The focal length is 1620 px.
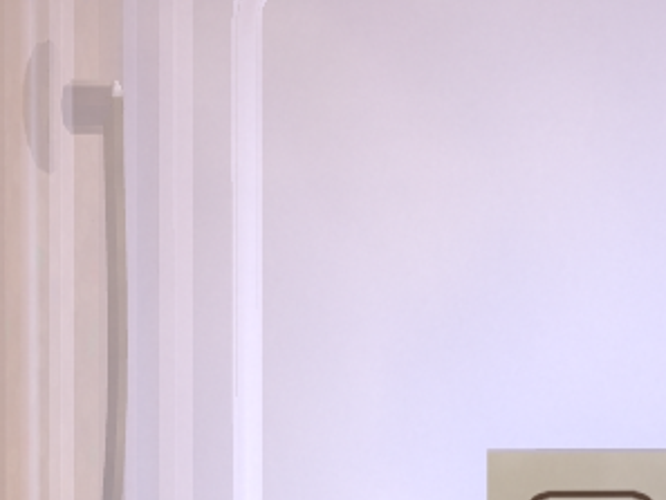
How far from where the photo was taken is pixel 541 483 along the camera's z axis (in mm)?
78

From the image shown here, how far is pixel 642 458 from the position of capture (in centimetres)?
7.7

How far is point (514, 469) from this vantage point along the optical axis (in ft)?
0.255

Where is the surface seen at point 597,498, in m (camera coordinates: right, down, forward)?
(0.013, 0.012, 0.077)

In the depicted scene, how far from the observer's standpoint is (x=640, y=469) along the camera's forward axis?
7.7cm

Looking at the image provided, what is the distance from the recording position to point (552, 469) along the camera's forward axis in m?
0.077

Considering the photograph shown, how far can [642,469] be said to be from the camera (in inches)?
3.03

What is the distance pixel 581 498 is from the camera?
0.077 metres

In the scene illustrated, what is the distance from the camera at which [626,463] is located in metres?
0.077

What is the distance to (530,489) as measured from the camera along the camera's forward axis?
0.078m
